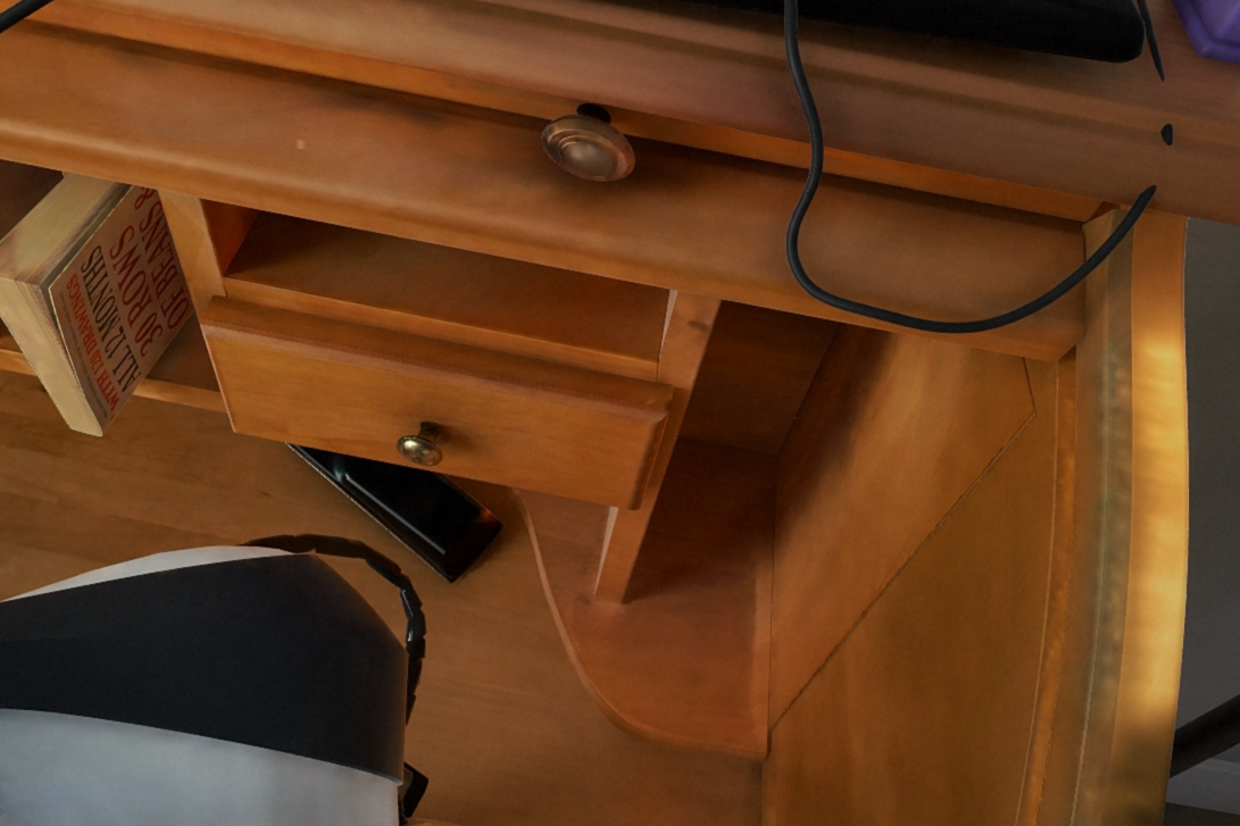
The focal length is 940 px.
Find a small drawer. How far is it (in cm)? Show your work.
Position in the image: (601, 423)
Edge pixels: (211, 360), (657, 449)
Span in pixels = sqrt((657 - 211)**2 + (449 - 360)**2) = 455 px
True span ~ 20.5 cm
Depth = focal length * true span / span in pixels = 940 * 20.5 / 455 = 42.4 cm
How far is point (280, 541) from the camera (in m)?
0.363
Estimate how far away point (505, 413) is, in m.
0.419
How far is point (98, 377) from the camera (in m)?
0.434
